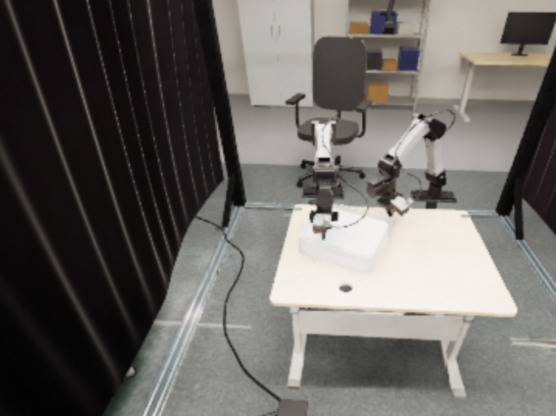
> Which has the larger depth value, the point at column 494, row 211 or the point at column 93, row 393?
point at column 494, row 211
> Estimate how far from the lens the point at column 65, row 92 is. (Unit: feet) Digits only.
4.1
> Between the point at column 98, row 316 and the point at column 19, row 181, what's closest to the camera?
point at column 19, row 181
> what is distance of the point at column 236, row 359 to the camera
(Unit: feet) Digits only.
5.1
